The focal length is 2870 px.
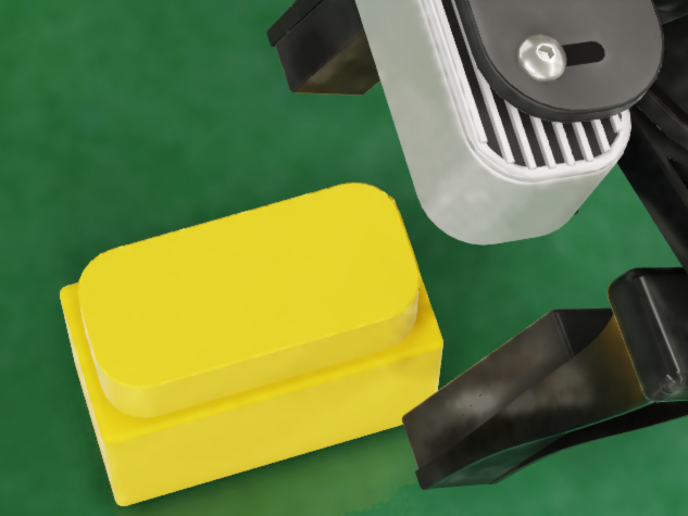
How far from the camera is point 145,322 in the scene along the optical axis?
1.629 feet

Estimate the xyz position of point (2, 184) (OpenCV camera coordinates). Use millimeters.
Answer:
(-67, -15, 567)

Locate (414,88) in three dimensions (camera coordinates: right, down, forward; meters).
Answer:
(0.009, -0.022, 0.378)

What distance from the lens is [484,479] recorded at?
501 millimetres

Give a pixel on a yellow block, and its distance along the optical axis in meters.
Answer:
[248,334], 0.496 meters

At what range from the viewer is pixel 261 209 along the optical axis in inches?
19.87

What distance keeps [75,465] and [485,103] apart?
0.200 m

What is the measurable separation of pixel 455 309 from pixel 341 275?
0.062 m

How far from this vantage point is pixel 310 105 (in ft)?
1.883

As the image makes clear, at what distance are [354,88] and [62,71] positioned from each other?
0.077m

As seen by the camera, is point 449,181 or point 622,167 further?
point 622,167

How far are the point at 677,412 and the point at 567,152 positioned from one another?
0.116 m

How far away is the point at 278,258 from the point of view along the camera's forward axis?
50.1 cm

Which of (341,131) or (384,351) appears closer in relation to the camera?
(384,351)

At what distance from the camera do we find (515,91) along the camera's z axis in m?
0.364

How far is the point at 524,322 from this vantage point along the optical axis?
0.557 meters

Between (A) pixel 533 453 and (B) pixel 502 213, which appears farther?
(A) pixel 533 453

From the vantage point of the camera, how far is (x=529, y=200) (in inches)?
14.59
